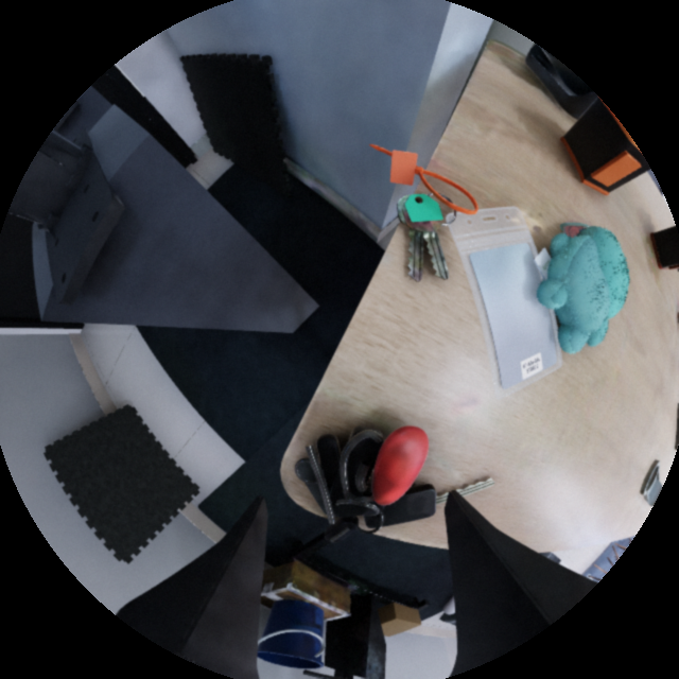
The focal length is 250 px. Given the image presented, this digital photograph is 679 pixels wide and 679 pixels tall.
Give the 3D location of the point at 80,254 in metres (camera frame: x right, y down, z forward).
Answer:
(-0.133, -0.044, 0.068)

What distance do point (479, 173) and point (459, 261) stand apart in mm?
76

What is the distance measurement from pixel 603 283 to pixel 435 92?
1.278 ft

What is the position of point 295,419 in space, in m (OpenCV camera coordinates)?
(-0.169, 0.307, 0.895)

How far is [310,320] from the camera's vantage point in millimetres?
889

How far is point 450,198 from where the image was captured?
0.126 metres

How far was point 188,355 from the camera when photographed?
0.911 meters

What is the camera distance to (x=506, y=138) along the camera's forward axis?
123 mm

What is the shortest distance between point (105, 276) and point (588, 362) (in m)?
0.372

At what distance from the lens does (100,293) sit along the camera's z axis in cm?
11.8

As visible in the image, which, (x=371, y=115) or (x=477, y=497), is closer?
(x=477, y=497)

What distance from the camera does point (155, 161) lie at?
87mm

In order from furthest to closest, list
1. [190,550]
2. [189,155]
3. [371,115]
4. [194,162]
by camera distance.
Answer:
[194,162] > [189,155] > [190,550] > [371,115]

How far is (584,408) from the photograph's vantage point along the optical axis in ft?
0.406

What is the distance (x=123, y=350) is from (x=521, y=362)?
1.485 m

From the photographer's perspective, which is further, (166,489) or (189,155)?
(189,155)

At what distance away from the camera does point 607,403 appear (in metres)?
0.122
